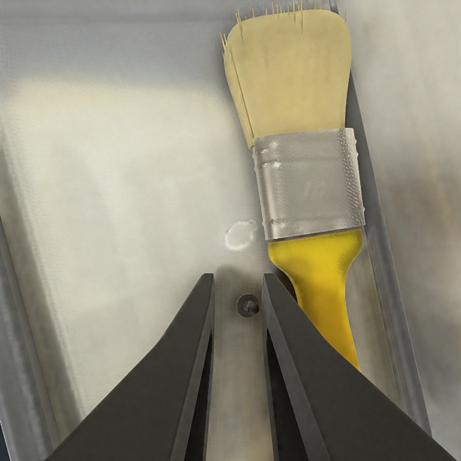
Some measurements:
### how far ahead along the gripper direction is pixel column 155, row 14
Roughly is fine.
5 cm

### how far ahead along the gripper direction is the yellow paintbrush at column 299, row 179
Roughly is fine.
2 cm

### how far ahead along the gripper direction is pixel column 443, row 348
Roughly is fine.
1 cm

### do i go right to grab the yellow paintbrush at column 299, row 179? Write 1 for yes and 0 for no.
1

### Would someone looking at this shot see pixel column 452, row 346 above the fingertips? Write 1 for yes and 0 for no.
0

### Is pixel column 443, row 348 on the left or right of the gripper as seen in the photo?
right

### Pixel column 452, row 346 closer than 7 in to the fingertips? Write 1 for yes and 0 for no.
1

